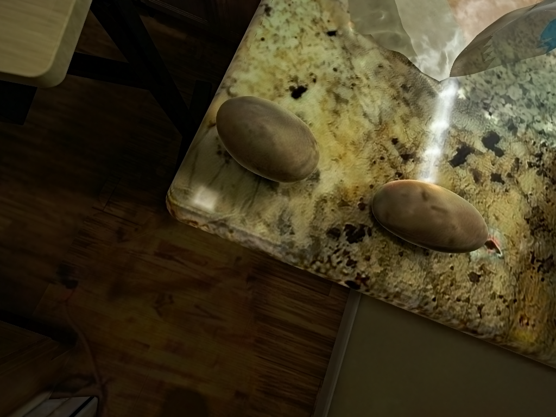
Q: Under 2.7 inches from the camera, the brown potato seen at column 280, row 154?
a: Yes
b: No
A: b
Q: Under 3.9 inches from the camera, point column 365, row 217?
a: Yes
b: No
A: b
Q: Under 11 inches from the camera, point column 309, row 69?
a: Yes
b: No
A: a
Q: Under 16 inches from the camera, point column 111, row 375?
a: Yes
b: No
A: b
Q: Under 100 inches from the camera, point column 94, row 89?
a: Yes
b: No
A: a
